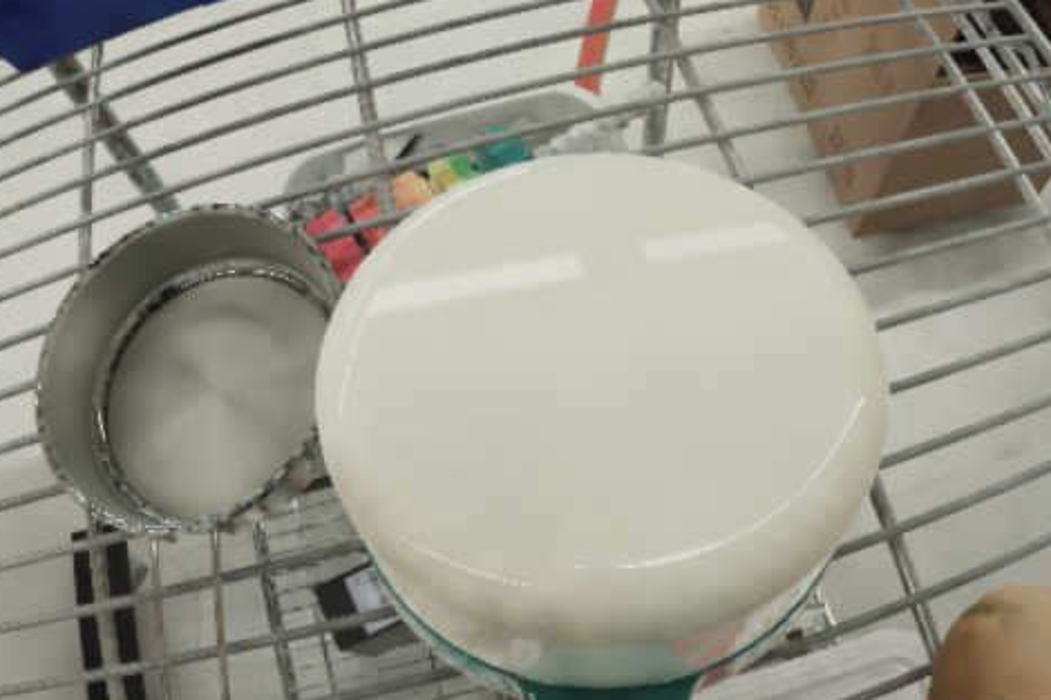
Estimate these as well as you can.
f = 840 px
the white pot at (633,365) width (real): 12 cm
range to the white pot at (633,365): 16 cm
